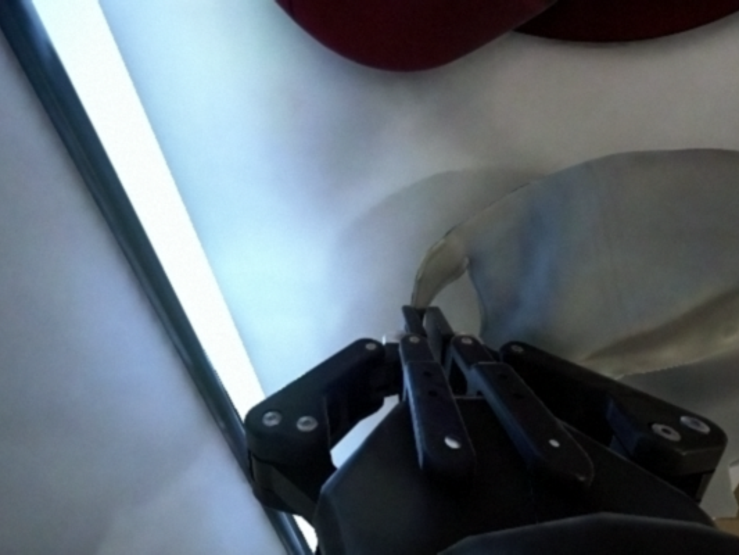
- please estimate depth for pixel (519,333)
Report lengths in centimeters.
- About 13.1 cm.
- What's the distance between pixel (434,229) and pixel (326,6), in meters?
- Roughly 0.129 m in a straight line.
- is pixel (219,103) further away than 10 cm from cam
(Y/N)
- Y
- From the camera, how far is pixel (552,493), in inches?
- Close to 2.6 in.
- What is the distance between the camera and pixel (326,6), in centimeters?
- 12.3 cm.
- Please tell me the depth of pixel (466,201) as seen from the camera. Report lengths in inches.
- Maybe 7.6 in.
